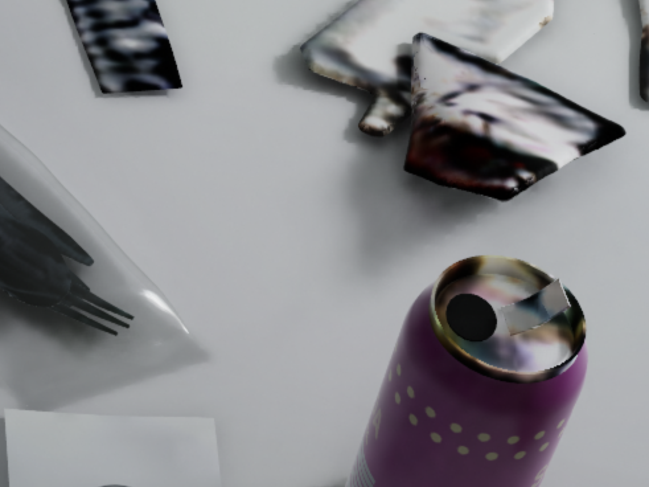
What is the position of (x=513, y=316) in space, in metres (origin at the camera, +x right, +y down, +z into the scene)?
(0.064, 0.025, 0.897)

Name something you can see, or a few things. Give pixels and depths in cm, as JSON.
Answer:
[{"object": "purple soda can", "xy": [454, 405], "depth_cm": 88.5}, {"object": "black-and-white rectangle", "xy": [116, 37], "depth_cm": 113.1}]

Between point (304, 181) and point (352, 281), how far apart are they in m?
0.057

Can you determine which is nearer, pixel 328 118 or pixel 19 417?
pixel 19 417

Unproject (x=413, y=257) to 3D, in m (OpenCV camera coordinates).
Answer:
(0.036, 0.006, 1.081)

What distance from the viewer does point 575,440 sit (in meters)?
1.030

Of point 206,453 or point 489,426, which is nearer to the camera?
point 489,426

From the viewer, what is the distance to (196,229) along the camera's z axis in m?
1.065

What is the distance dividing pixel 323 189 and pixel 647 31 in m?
0.200

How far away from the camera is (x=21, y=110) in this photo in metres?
1.092

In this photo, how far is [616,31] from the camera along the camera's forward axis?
47.71 inches

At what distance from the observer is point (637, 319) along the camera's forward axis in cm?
108.4

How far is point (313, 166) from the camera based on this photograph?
1106mm

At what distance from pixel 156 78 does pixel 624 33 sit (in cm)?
23.1

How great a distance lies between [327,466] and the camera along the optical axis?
0.993 metres

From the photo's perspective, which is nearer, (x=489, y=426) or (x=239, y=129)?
(x=489, y=426)

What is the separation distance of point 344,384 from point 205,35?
201 mm

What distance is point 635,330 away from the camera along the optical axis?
107.9 cm
